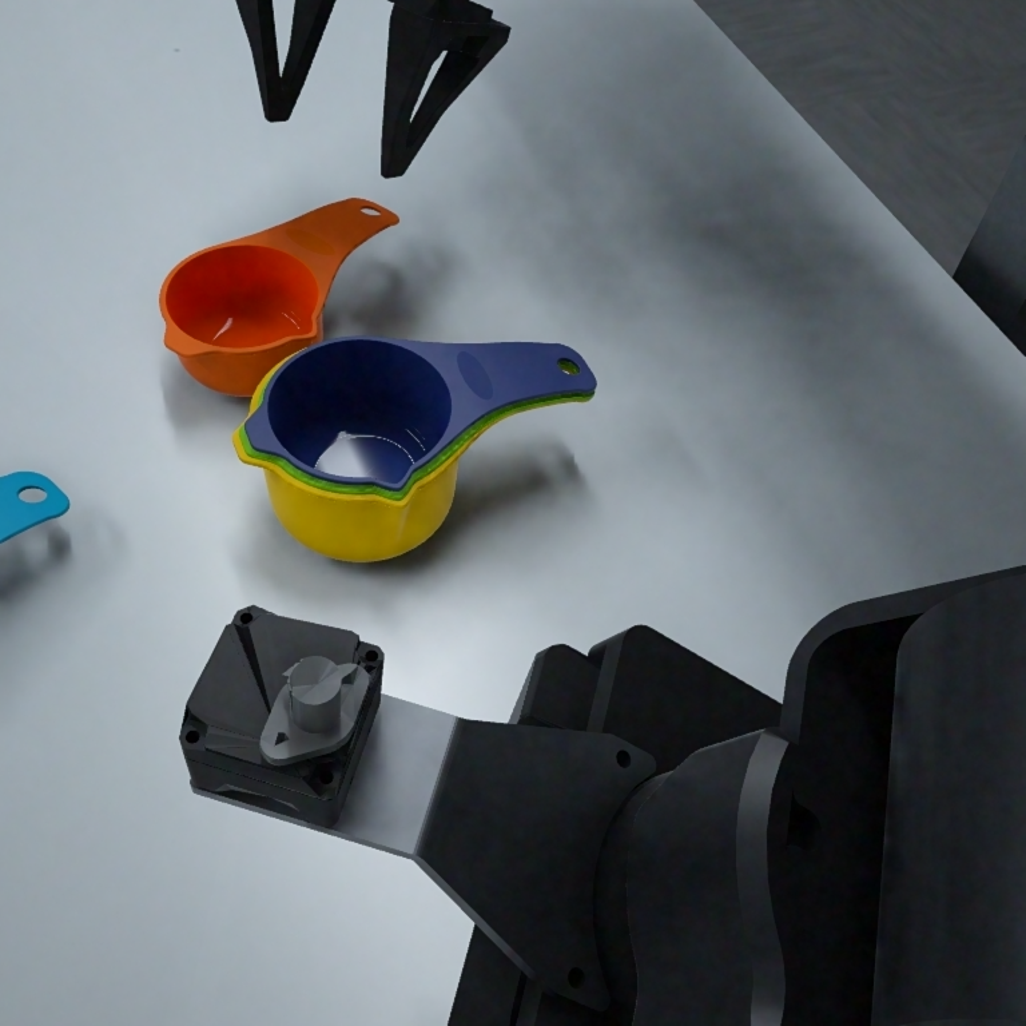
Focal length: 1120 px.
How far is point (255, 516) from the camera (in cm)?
47.1
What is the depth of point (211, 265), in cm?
51.5
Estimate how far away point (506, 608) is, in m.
0.453
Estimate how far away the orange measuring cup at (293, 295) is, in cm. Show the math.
True size ≈ 5.9 cm
Opposite edges: (246, 236), (323, 333)
Size in the image = √((323 - 246)² + (333 - 236)²) = 124 px
Distance = focal length × true size / size in the image = 1120 × 5.9 / 124 = 53.3 cm
